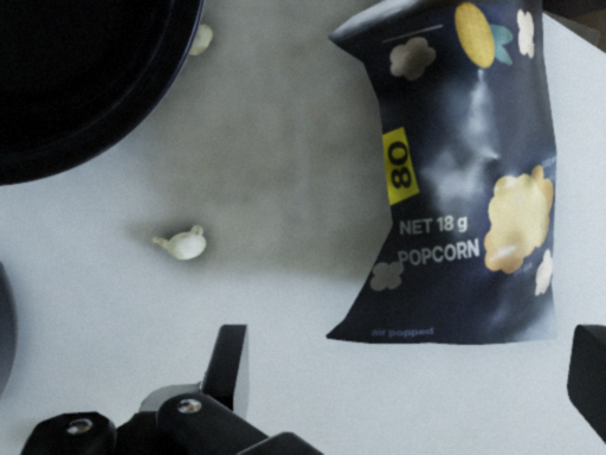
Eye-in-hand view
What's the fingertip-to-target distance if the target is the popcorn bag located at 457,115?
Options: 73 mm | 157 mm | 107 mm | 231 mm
107 mm
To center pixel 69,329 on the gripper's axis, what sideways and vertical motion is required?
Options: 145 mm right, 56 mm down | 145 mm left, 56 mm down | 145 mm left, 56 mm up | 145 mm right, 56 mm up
145 mm left, 56 mm down
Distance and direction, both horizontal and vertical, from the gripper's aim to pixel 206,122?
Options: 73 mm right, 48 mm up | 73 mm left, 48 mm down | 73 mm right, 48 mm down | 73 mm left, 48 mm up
73 mm left, 48 mm up
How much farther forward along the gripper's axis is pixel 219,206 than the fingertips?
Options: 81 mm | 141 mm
141 mm
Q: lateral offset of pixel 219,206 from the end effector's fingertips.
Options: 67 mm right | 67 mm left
67 mm left
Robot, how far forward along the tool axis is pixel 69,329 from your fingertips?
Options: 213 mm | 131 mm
131 mm
